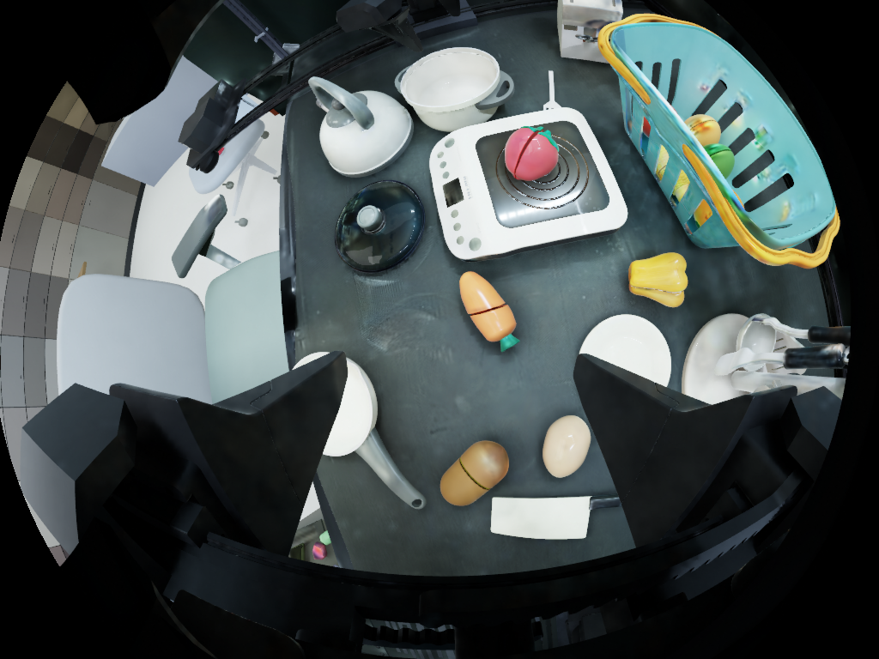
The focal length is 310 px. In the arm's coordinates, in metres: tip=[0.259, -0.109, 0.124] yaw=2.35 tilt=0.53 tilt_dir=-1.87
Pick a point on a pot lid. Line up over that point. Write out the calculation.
Pot lid: at (364, 221)
Where the gripper would land: (501, 357)
Error right in the image ~ -0.138 m
Error up in the image ~ 0.141 m
Image right, in the arm's axes = (cos(yaw), sin(yaw)) = (cos(2.35), sin(2.35)) = (-0.703, 0.711)
Image up, in the arm's axes = (-sin(yaw), cos(yaw)) = (-0.711, -0.703)
Move = error right * image right + error up * image up = -0.138 * (-0.703, 0.711) + 0.141 * (-0.711, -0.703) = (-0.003, -0.197) m
New position = tip + move = (0.259, -0.109) + (-0.003, -0.197) = (0.256, -0.306) m
Length of the move = sqrt((-0.003)**2 + (-0.197)**2) = 0.197 m
Already lined up (within 0.02 m)? 0.197 >= 0.02, so no
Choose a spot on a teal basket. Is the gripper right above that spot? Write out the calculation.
Teal basket: at (633, 45)
Where the gripper would land: (501, 357)
Error right in the image ~ 0.160 m
Error up in the image ~ 0.296 m
Image right, in the arm's axes = (cos(yaw), sin(yaw)) = (cos(2.35), sin(2.35)) = (-0.703, 0.711)
Image up, in the arm's axes = (-sin(yaw), cos(yaw)) = (-0.711, -0.703)
Move = error right * image right + error up * image up = 0.160 * (-0.703, 0.711) + 0.296 * (-0.711, -0.703) = (-0.323, -0.094) m
New position = tip + move = (0.259, -0.109) + (-0.323, -0.094) = (-0.064, -0.203) m
Length of the move = sqrt((-0.323)**2 + (-0.094)**2) = 0.336 m
Lined up (within 0.02 m)? 0.336 >= 0.02, so no
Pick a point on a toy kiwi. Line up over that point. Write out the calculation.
Toy kiwi: at (482, 456)
Where the gripper would land: (501, 357)
Error right in the image ~ -0.010 m
Error up in the image ~ -0.087 m
Image right, in the arm's axes = (cos(yaw), sin(yaw)) = (cos(2.35), sin(2.35)) = (-0.703, 0.711)
Image up, in the arm's axes = (-sin(yaw), cos(yaw)) = (-0.711, -0.703)
Move = error right * image right + error up * image up = -0.010 * (-0.703, 0.711) + (-0.087) * (-0.711, -0.703) = (0.069, 0.054) m
New position = tip + move = (0.259, -0.109) + (0.069, 0.054) = (0.328, -0.055) m
Length of the move = sqrt(0.069**2 + 0.054**2) = 0.088 m
Already lined up (within 0.02 m)? 0.088 >= 0.02, so no
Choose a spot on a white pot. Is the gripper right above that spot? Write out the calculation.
White pot: at (439, 95)
Where the gripper would land: (501, 357)
Error right in the image ~ -0.065 m
Error up in the image ~ 0.340 m
Image right, in the arm's axes = (cos(yaw), sin(yaw)) = (cos(2.35), sin(2.35)) = (-0.703, 0.711)
Image up, in the arm's axes = (-sin(yaw), cos(yaw)) = (-0.711, -0.703)
Move = error right * image right + error up * image up = -0.065 * (-0.703, 0.711) + 0.340 * (-0.711, -0.703) = (-0.196, -0.285) m
New position = tip + move = (0.259, -0.109) + (-0.196, -0.285) = (0.063, -0.394) m
Length of the move = sqrt((-0.196)**2 + (-0.285)**2) = 0.346 m
Lined up (within 0.02 m)? 0.346 >= 0.02, so no
